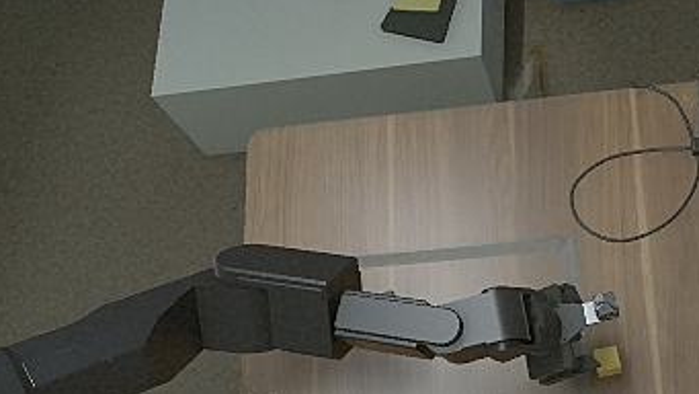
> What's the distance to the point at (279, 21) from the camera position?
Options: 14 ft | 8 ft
8 ft
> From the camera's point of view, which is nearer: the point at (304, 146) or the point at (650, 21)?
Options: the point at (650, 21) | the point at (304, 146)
the point at (304, 146)
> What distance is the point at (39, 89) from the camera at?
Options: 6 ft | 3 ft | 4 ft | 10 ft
10 ft
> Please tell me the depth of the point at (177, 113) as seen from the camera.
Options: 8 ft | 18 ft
8 ft
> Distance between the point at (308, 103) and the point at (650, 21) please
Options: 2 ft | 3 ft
3 ft
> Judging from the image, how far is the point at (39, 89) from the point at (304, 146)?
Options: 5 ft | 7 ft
5 ft
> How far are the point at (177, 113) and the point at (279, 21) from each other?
1 ft
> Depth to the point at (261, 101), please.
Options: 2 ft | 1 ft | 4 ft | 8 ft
8 ft
